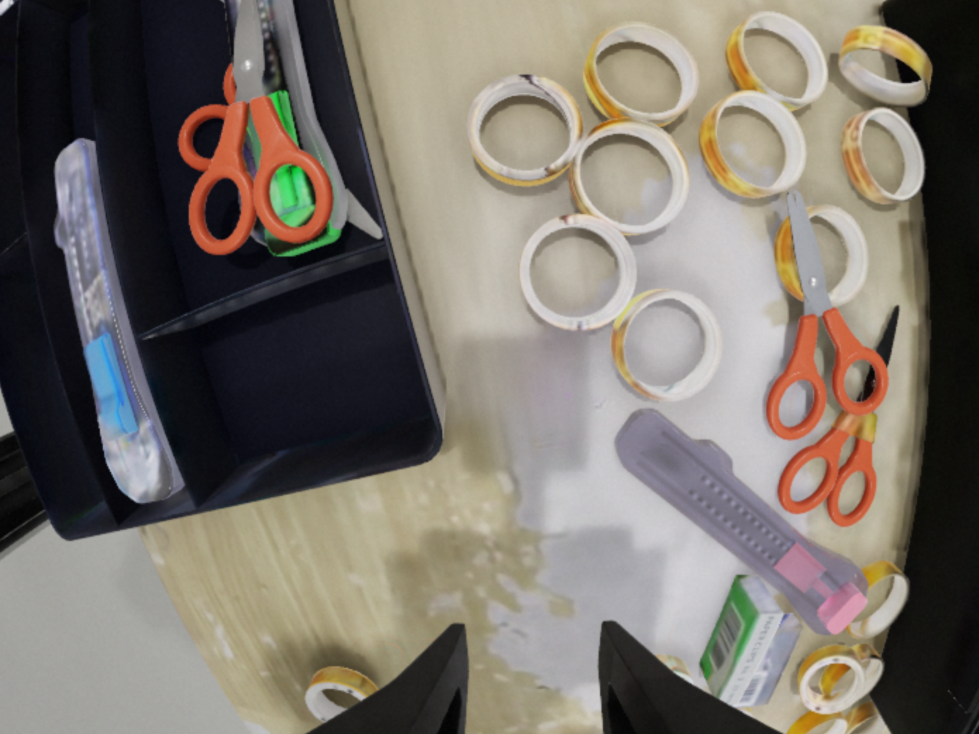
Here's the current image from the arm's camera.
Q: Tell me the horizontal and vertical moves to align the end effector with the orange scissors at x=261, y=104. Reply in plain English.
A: Slide 80 mm left and 134 mm up.
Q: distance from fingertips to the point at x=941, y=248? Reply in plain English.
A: 204 mm in a straight line.
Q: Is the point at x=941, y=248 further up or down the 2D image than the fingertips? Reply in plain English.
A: The point at x=941, y=248 is further up in the 2D image.
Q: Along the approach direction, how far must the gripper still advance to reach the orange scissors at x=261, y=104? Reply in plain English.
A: 50 mm or so.
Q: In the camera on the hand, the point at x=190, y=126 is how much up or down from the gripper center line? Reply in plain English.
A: You need 140 mm up.
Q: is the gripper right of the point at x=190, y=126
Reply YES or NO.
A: YES.
